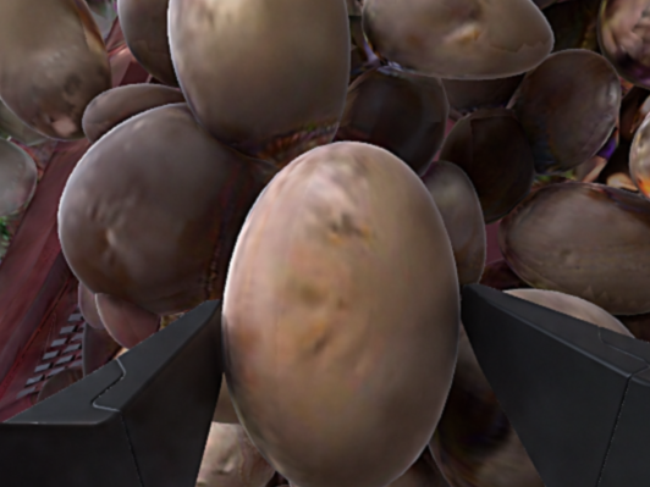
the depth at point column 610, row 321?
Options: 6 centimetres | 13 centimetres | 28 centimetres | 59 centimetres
13 centimetres
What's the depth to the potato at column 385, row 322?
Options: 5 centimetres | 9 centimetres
9 centimetres
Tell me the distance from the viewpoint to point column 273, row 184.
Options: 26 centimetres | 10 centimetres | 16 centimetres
10 centimetres
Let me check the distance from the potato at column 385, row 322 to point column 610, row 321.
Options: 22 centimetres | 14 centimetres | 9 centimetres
9 centimetres
